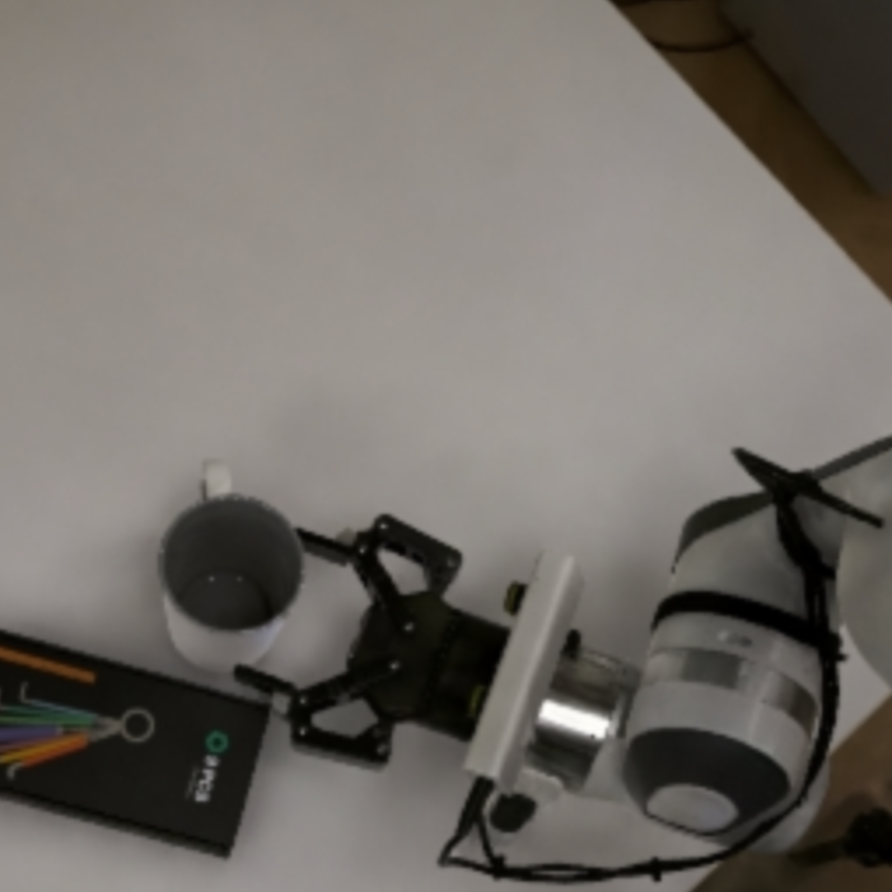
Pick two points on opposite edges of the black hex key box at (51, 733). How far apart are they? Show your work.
Actual size ≈ 9.9 cm
Opposite edges: (32, 807), (74, 650)
Size in pixels = √((74 − 32)² + (807 − 650)²) = 163 px
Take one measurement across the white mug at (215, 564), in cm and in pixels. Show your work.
Actual size ≈ 8.3 cm
Opposite edges: (164, 537), (293, 605)
Size in pixels = √((293 − 164)² + (605 − 537)²) = 146 px
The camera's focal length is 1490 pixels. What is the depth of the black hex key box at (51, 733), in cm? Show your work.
Depth = focal length × actual size ÷ size in pixels = 1490 × 9.9 ÷ 163 = 90.5 cm
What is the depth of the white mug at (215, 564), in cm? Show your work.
Depth = focal length × actual size ÷ size in pixels = 1490 × 8.3 ÷ 146 = 84.7 cm
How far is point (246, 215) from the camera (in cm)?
104.9
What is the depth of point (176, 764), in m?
0.917
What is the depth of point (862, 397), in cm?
109.7
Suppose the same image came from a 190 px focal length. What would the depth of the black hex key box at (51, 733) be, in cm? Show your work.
Depth = focal length × actual size ÷ size in pixels = 190 × 9.9 ÷ 163 = 11.5 cm
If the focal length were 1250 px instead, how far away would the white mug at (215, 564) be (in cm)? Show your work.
Depth = focal length × actual size ÷ size in pixels = 1250 × 8.3 ÷ 146 = 71.1 cm
